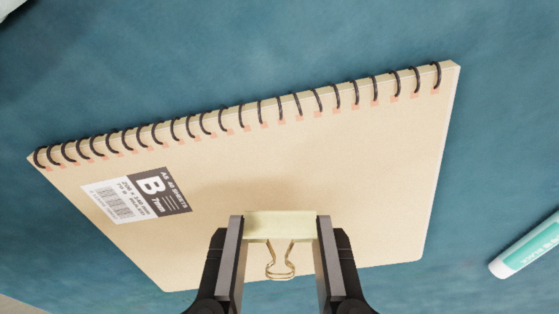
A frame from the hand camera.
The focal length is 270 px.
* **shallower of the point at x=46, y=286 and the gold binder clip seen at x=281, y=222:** the gold binder clip seen at x=281, y=222
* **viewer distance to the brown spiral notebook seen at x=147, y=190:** 0.153 metres
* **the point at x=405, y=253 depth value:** 0.192 metres
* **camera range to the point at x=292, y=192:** 0.154 metres
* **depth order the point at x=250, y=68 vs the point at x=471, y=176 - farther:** the point at x=471, y=176
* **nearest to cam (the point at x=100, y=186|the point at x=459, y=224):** the point at x=100, y=186
